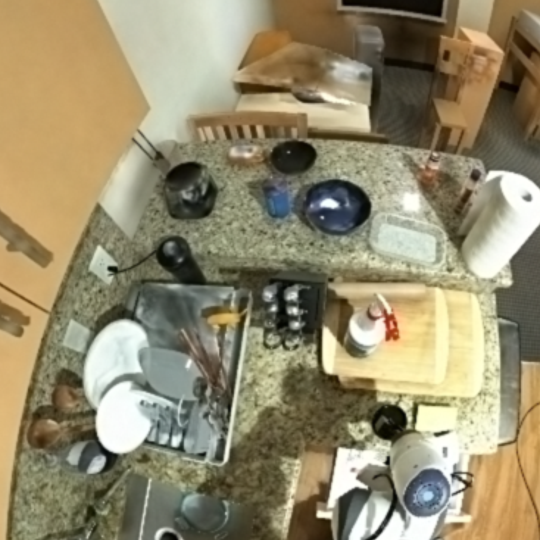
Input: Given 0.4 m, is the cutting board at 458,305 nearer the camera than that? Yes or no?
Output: no
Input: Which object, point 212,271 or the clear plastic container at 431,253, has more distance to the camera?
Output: point 212,271
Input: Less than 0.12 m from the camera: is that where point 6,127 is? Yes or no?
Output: no
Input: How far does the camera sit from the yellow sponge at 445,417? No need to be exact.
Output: 0.69 m
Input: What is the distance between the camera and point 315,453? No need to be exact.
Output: 1.44 m
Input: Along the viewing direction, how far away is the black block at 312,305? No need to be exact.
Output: 0.72 m
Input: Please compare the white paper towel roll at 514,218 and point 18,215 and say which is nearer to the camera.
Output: point 18,215
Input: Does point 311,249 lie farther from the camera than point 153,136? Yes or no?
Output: no
